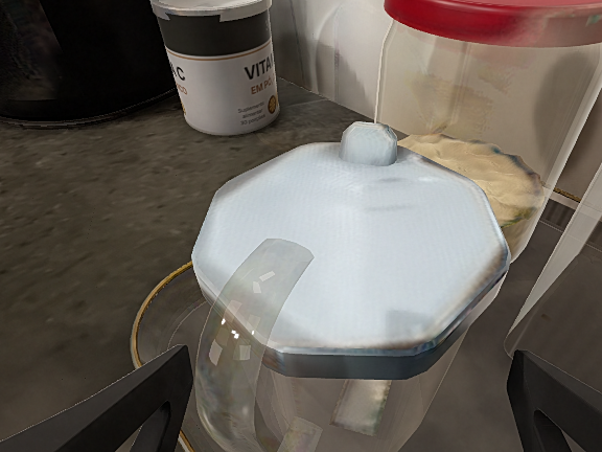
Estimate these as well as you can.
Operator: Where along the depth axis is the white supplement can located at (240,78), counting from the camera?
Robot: ~13.1 inches.
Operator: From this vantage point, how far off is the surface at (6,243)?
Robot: ~10.8 inches.
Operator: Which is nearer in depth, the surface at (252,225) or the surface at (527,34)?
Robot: The surface at (252,225).
